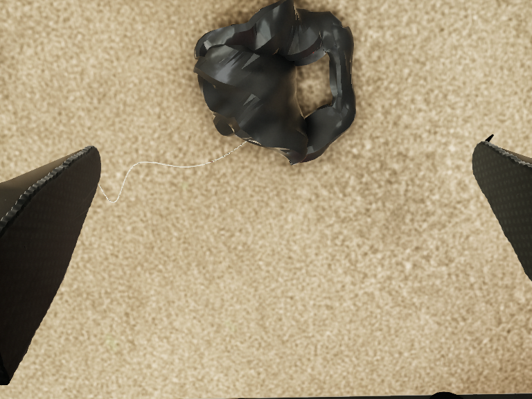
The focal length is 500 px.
Q: how far ahead along the gripper direction is pixel x=136, y=96
Tell me briefly.
A: 83 mm more.
Q: offset fingertips→pixel x=33, y=361, gripper frame, all three axes
Tell me briefly.
A: Pixel x=33, y=361 is 111 mm left, 125 mm down and 39 mm forward.
Q: how far r the fingers from pixel x=500, y=264
Tell me briefly.
A: 145 mm.
Q: For alignment with pixel x=136, y=96, is a left correction of the hand required?
A: yes
